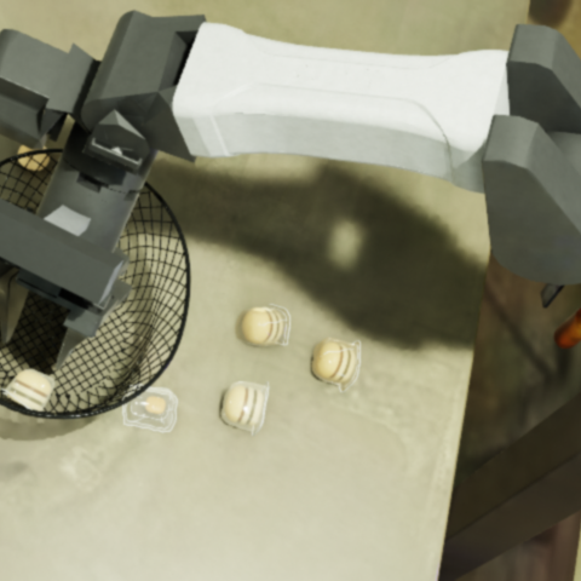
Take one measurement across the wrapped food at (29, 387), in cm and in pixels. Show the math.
Actual size ≈ 2.9 cm
Edges: (13, 379), (49, 397)
Size in pixels = √((49 - 13)² + (397 - 379)²) = 40 px
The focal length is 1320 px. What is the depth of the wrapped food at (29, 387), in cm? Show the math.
Distance from the camera = focal length × actual size / size in pixels = 1320 × 2.9 / 40 = 95.7 cm
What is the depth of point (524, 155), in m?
0.67
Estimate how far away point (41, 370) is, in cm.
99.0
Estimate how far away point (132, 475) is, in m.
0.97
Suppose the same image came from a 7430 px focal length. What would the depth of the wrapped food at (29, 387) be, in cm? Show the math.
Distance from the camera = focal length × actual size / size in pixels = 7430 × 2.9 / 40 = 538.7 cm
